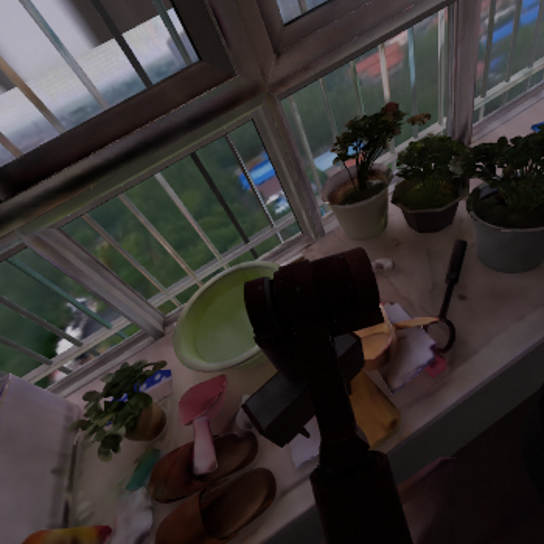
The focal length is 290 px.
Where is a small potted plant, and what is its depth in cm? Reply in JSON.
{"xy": [429, 210], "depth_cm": 79.2}
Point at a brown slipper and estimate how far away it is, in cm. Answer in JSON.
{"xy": [196, 541], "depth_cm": 51.9}
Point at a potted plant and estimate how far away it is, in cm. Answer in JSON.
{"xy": [519, 207], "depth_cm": 64.7}
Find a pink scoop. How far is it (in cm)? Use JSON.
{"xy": [198, 398], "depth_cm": 74.6}
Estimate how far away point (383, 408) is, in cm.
58.0
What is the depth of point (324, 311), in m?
0.222
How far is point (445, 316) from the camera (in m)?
0.672
